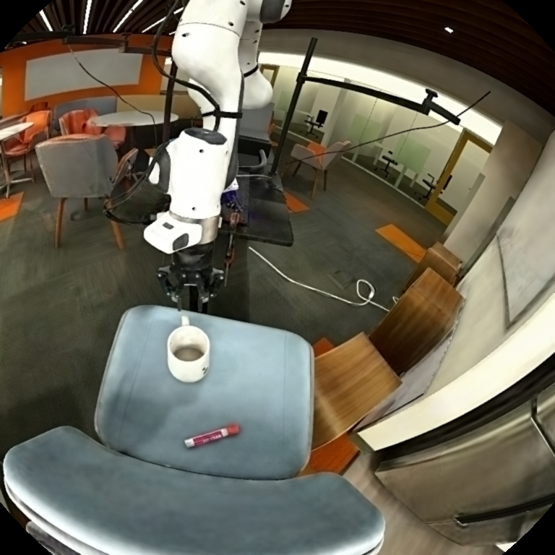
**Question:** Going by depth from the camera, is the chair at pixel (79,168) the nearer one relative to the round table at pixel (127,123)?
a: No
b: Yes
**Answer:** b: Yes

**Question:** Guess how far the white mug at pixel (191,369) is from the lens.
a: 8.7 in
b: 12.4 in
c: 6.1 in
d: 17.8 in
**Answer:** d: 17.8 in

**Question:** Assess if the point at (22,358) is at a larger distance from the camera than the point at (201,266).
a: Yes
b: No
**Answer:** a: Yes

**Question:** Let me know whether the point at (340,321) is farther from the camera than 200 in.
a: No
b: Yes
**Answer:** a: No

**Question:** Given the point at (105,320) and the point at (545,246), return the one closer to the camera.
a: the point at (545,246)
b: the point at (105,320)
**Answer:** a: the point at (545,246)

**Question:** depth from camera for the point at (94,280)
a: 92.3 in
b: 171.2 in
c: 26.8 in
d: 49.8 in
**Answer:** d: 49.8 in

**Question:** what is distance of the point at (352,261) to the camera
a: 45.2 in
b: 23.7 in
c: 164.8 in
d: 86.3 in
**Answer:** d: 86.3 in

**Question:** Please compute the straight-line distance between the chair at pixel (79,168) and the round table at pixel (127,123).
a: 78.7 in
b: 32.0 in
c: 50.2 in
d: 123.4 in
**Answer:** b: 32.0 in

